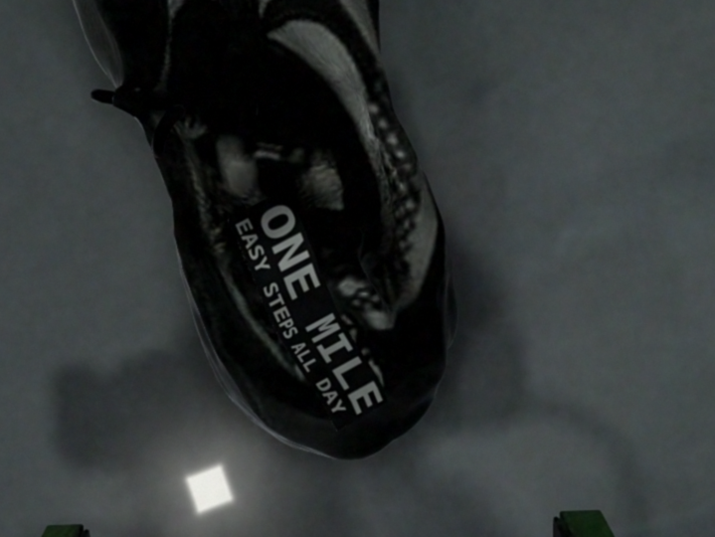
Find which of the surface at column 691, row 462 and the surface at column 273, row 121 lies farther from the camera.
surface at column 691, row 462
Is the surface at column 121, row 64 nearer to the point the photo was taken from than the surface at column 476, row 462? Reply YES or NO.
YES
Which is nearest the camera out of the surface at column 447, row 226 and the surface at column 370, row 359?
surface at column 370, row 359
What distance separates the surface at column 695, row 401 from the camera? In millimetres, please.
267
